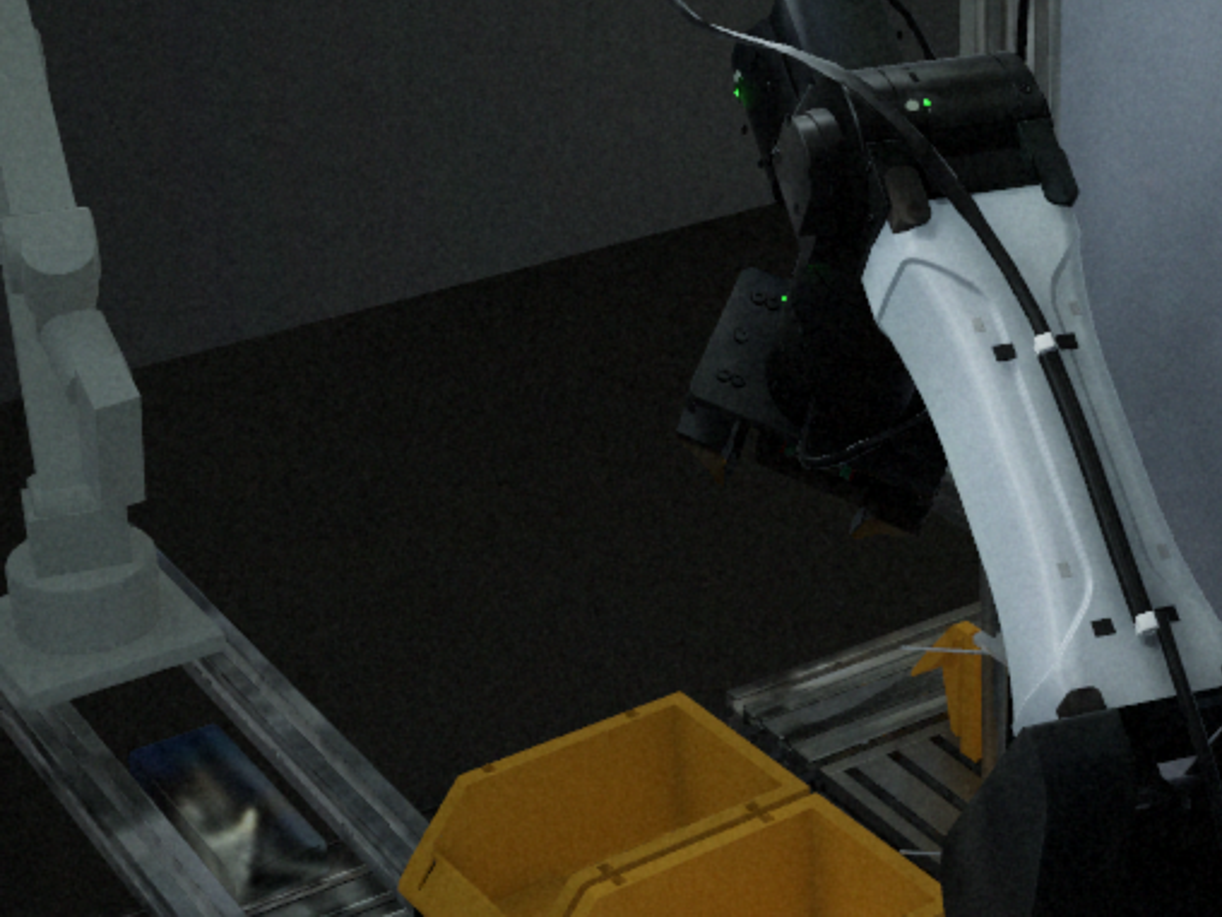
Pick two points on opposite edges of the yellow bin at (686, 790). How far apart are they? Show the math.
True size ≈ 20.1 cm
Edges: (397, 890), (759, 751)
Size in pixels = √((759 − 397)² + (890 − 751)²) = 388 px
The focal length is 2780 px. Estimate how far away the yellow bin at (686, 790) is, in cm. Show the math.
Depth = focal length × true size ÷ size in pixels = 2780 × 20.1 ÷ 388 = 144.0 cm
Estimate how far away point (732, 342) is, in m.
1.062
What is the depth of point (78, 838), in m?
2.878
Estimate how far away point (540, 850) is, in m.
1.479
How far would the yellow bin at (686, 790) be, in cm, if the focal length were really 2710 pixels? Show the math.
Depth = focal length × true size ÷ size in pixels = 2710 × 20.1 ÷ 388 = 140.4 cm
